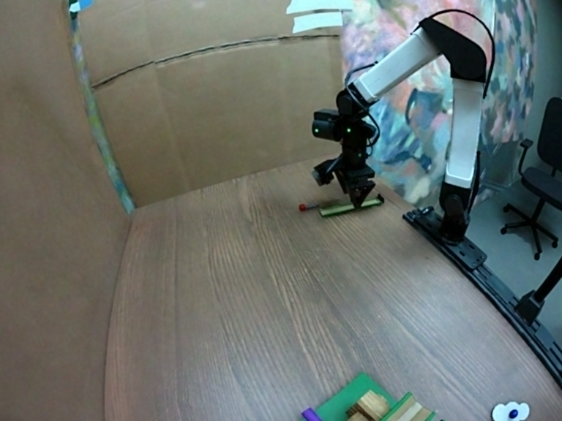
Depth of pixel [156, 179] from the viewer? 0.738 meters.
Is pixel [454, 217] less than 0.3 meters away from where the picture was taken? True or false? False.
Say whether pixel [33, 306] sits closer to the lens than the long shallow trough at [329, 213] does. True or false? True.
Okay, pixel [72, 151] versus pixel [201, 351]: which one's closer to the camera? Pixel [201, 351].
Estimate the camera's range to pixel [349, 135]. 0.491 meters.
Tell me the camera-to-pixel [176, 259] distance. 0.541 meters.
